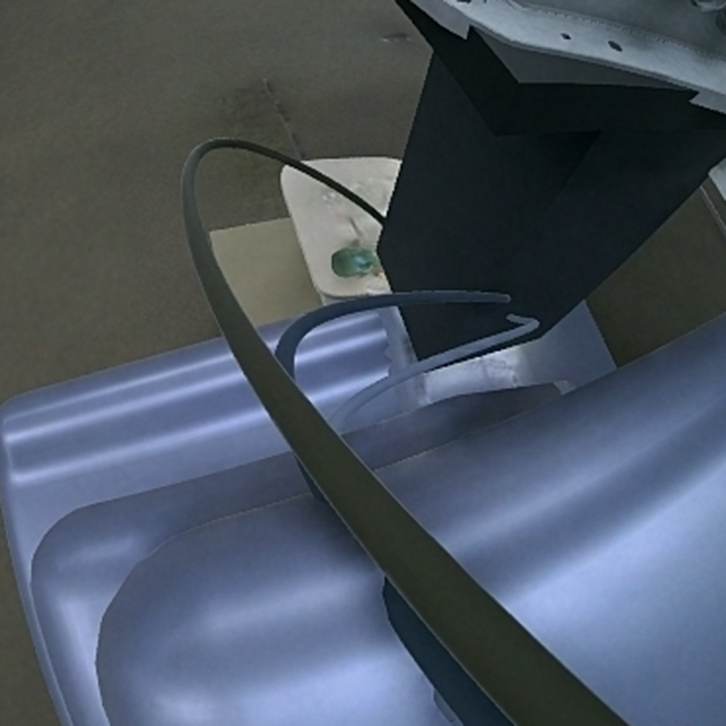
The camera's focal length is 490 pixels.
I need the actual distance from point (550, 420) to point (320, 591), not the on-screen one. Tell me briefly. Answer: The distance from point (550, 420) to point (320, 591) is 52 millimeters.
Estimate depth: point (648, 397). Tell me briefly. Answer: Point (648, 397) lies at roughly 87 millimeters from the camera.
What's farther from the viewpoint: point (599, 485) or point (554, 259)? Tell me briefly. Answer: Of the two, point (599, 485) and point (554, 259), the farther is point (554, 259).
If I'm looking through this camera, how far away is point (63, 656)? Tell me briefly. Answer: The distance from the camera to point (63, 656) is 110 millimeters.
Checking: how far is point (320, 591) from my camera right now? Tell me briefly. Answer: Along the camera's viewing axis, point (320, 591) is 63 millimeters out.
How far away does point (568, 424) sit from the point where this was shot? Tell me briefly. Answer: Point (568, 424) sits 85 millimeters from the camera.
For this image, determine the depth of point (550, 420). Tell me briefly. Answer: The z-distance from the camera to point (550, 420) is 88 millimeters.
